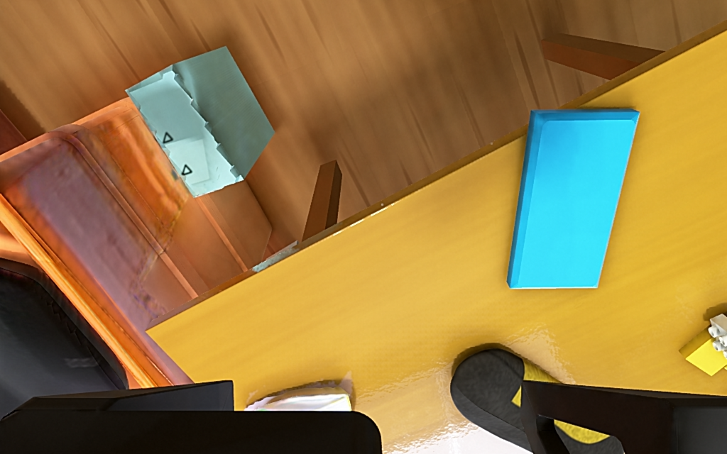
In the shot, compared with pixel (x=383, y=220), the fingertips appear lower.
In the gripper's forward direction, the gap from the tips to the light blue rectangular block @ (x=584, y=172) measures 6 inches.
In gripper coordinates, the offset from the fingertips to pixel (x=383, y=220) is 0 inches to the right, 2 inches up and 7 inches forward.
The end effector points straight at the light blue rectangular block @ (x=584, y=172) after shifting 5 inches to the right and 3 inches up.
